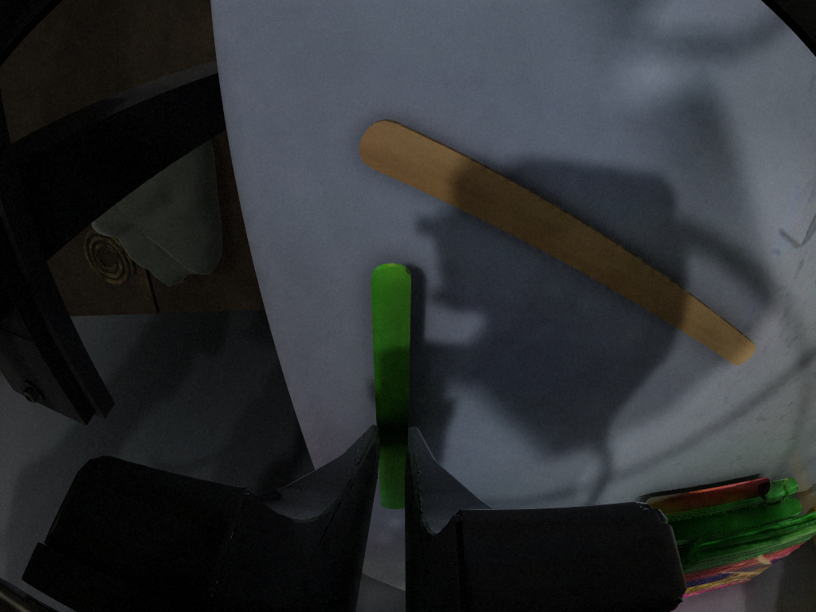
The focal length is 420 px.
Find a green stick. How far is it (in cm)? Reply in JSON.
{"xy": [391, 435], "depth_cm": 14.0}
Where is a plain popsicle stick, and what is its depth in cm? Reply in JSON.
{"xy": [603, 260], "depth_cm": 9.8}
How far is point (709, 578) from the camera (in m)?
0.18
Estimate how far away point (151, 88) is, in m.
0.23
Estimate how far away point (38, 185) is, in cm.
13.9
